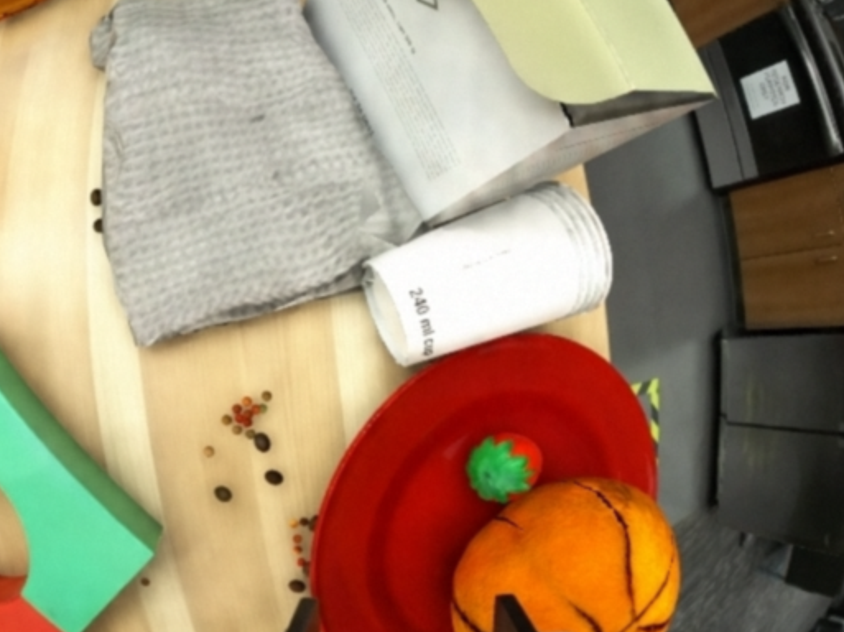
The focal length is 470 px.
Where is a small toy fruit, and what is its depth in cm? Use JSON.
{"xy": [505, 464], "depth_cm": 23.6}
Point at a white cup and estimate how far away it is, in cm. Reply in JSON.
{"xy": [533, 274], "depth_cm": 21.1}
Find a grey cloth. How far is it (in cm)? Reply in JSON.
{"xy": [211, 122], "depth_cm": 20.0}
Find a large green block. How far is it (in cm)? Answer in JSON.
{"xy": [79, 499], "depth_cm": 16.9}
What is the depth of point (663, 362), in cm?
173.2
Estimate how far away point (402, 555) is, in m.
0.253
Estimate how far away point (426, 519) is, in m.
0.258
